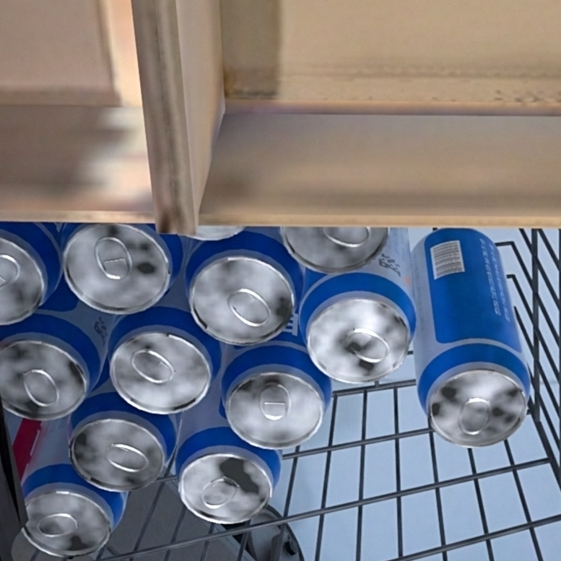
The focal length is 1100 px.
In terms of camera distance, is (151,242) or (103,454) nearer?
(151,242)

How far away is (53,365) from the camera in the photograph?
1.989ft

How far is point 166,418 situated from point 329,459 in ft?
0.508

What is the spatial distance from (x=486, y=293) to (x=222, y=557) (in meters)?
0.558

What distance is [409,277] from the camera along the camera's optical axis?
0.612 meters

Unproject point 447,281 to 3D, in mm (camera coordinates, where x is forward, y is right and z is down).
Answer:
(663, 101, 1)

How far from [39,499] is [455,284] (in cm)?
28.1

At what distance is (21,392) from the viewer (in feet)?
2.025

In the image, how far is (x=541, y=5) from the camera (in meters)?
0.281

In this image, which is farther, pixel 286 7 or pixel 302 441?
pixel 302 441

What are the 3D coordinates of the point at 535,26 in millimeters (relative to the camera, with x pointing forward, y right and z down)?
(284, 66, -66)

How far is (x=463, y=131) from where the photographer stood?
285 millimetres

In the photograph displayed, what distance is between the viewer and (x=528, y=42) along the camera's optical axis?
0.286 m

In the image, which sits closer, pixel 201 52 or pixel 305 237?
pixel 201 52

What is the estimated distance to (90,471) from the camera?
2.121 feet

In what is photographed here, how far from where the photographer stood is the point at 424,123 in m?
0.290

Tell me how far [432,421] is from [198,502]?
0.496 feet
